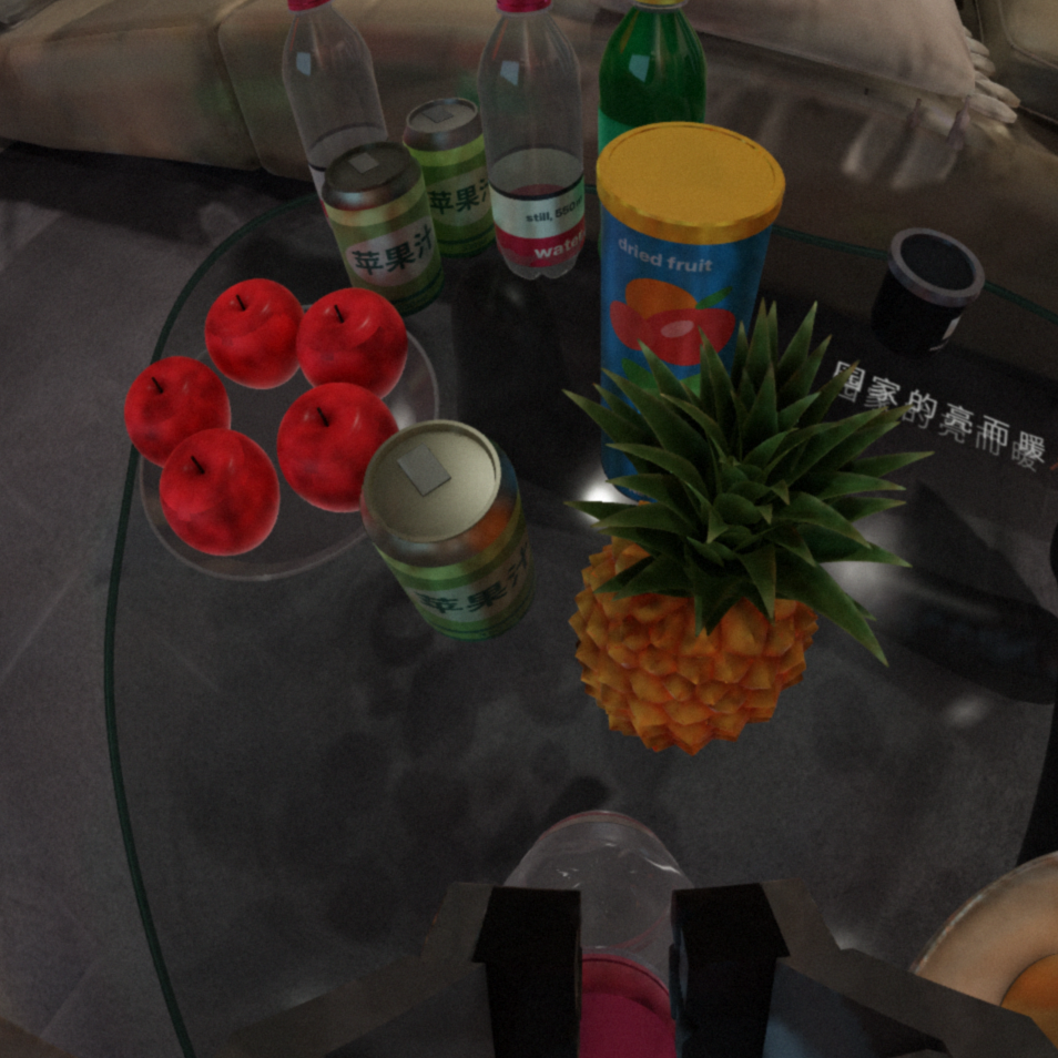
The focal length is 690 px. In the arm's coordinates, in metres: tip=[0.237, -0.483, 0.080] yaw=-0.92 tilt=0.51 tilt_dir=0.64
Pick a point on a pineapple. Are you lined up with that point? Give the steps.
Pineapple: pixel (734, 562)
Going straight down, the gripper lands at: (614, 891)
Gap right in the image ≈ 0.035 m
Gap up in the image ≈ 0.091 m
Image right, in the arm's axes = (cos(yaw), sin(yaw)) = (cos(-0.92), sin(-0.92)) = (0.606, -0.796)
Image up, in the arm's axes = (-sin(yaw), cos(yaw)) = (0.796, 0.606)
Move = gap right · image right + gap up · image up = 0.035 · (0.606, -0.796) + 0.091 · (0.796, 0.606) = (0.094, 0.027) m
New position = tip + move = (0.237, -0.483) + (0.094, 0.027) = (0.331, -0.456) m
Distance to move = √(0.094² + 0.027²) = 0.098 m
Lined up (within 0.02 m)? 0.098 ≥ 0.02, so no
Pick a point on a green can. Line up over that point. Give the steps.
Green can: pixel (406, 253)
Going straight down, the gripper lands at: (614, 891)
Gap right in the image ≈ -0.131 m
Gap up in the image ≈ 0.345 m
Image right, in the arm's axes = (cos(yaw), sin(yaw)) = (cos(-0.92), sin(-0.92)) = (0.606, -0.796)
Image up, in the arm's axes = (-sin(yaw), cos(yaw)) = (0.796, 0.606)
Move = gap right · image right + gap up · image up = -0.131 · (0.606, -0.796) + 0.345 · (0.796, 0.606) = (0.195, 0.313) m
New position = tip + move = (0.237, -0.483) + (0.195, 0.313) = (0.432, -0.170) m
Distance to move = √(0.195² + 0.313²) = 0.369 m
Lined up before moving (within 0.02 m)? 0.369 ≥ 0.02, so no
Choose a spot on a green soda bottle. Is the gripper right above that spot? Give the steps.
Green soda bottle: pixel (647, 92)
Going straight down, the gripper lands at: (614, 891)
Gap right in the image ≈ 0.019 m
Gap up in the image ≈ 0.358 m
Image right, in the arm's axes = (cos(yaw), sin(yaw)) = (cos(-0.92), sin(-0.92)) = (0.606, -0.796)
Image up, in the arm's axes = (-sin(yaw), cos(yaw)) = (0.796, 0.606)
Move = gap right · image right + gap up · image up = 0.019 · (0.606, -0.796) + 0.358 · (0.796, 0.606) = (0.296, 0.202) m
New position = tip + move = (0.237, -0.483) + (0.296, 0.202) = (0.533, -0.281) m
Distance to move = √(0.296² + 0.202²) = 0.358 m
Lined up (within 0.02 m)? 0.358 ≥ 0.02, so no
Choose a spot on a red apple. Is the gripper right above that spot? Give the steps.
Red apple: pixel (229, 507)
Going straight down, the gripper lands at: (614, 891)
Gap right in the image ≈ -0.193 m
Gap up in the image ≈ 0.157 m
Image right, in the arm's axes = (cos(yaw), sin(yaw)) = (cos(-0.92), sin(-0.92)) = (0.606, -0.796)
Image up, in the arm's axes = (-sin(yaw), cos(yaw)) = (0.796, 0.606)
Move = gap right · image right + gap up · image up = -0.193 · (0.606, -0.796) + 0.157 · (0.796, 0.606) = (0.008, 0.249) m
New position = tip + move = (0.237, -0.483) + (0.008, 0.249) = (0.245, -0.234) m
Distance to move = √(0.008² + 0.249²) = 0.249 m
Lined up (within 0.02 m)? 0.249 ≥ 0.02, so no
